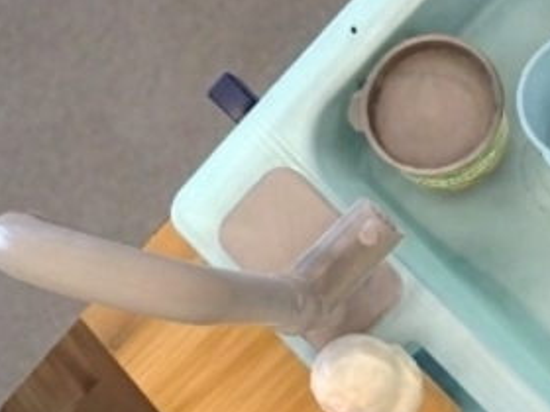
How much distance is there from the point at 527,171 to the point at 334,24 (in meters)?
0.12

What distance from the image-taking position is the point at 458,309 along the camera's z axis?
0.36m

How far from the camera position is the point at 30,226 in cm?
24.9

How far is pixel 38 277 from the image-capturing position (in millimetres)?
242

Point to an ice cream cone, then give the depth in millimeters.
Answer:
(358, 389), 314 millimeters

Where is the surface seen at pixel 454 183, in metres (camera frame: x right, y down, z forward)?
(0.090, -0.011, 0.393)

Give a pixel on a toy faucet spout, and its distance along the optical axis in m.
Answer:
(156, 297), 0.236 m

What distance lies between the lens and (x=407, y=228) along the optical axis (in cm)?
41.5

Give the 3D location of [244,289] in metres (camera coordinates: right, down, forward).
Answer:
(-0.009, 0.027, 0.261)

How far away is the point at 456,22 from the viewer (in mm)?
419

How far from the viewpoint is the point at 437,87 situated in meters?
0.38

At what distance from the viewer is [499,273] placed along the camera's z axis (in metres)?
0.40

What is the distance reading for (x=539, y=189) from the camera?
0.40m
